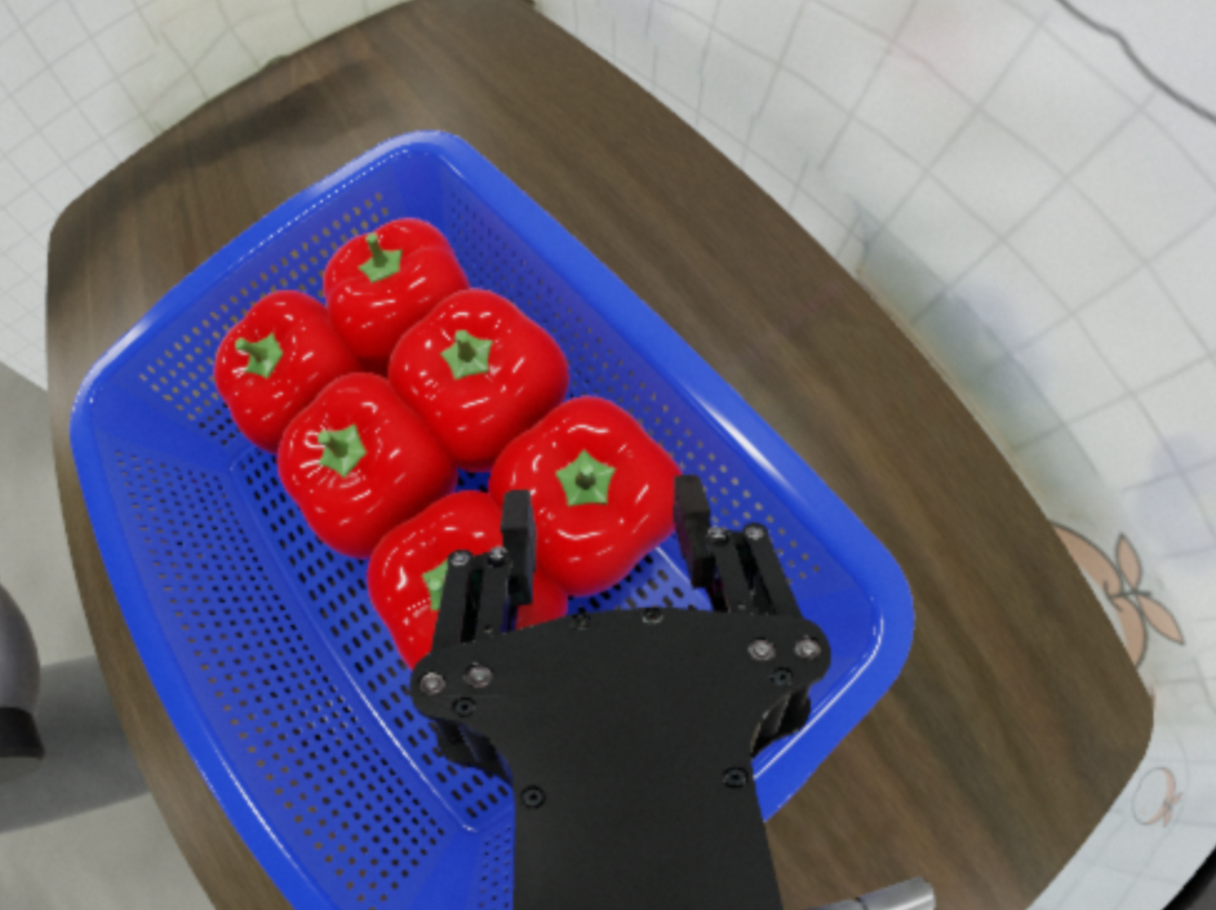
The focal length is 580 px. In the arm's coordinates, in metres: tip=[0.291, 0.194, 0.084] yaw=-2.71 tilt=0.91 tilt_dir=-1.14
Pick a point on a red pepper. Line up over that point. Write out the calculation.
Red pepper: at (474, 353)
Going straight down, the gripper lands at: (603, 536)
Error right in the image ≈ -0.048 m
Error up in the image ≈ 0.080 m
Image right, in the arm's axes = (cos(yaw), sin(yaw)) = (cos(-2.71), sin(-2.71)) = (-0.908, -0.418)
Image up, in the arm's axes = (-sin(yaw), cos(yaw)) = (0.418, -0.908)
Move = error right · image right + error up · image up = -0.048 · (-0.908, -0.418) + 0.080 · (0.418, -0.908) = (0.077, -0.053) m
Goal = tip + move = (0.291, 0.194) + (0.077, -0.053) = (0.368, 0.141) m
Distance to move = √(0.077² + (-0.053)²) = 0.093 m
Lined up before moving (within 0.02 m)? 0.093 ≥ 0.02, so no
